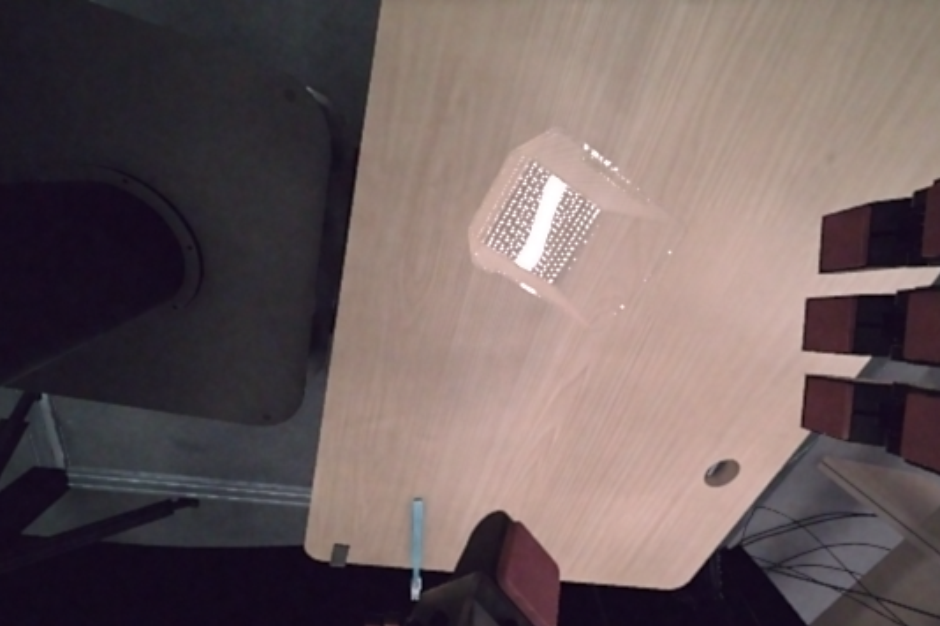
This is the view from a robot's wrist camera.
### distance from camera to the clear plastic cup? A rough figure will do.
13in.

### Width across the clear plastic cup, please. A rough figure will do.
5in.

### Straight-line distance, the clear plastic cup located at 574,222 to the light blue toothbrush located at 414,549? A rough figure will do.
18in.

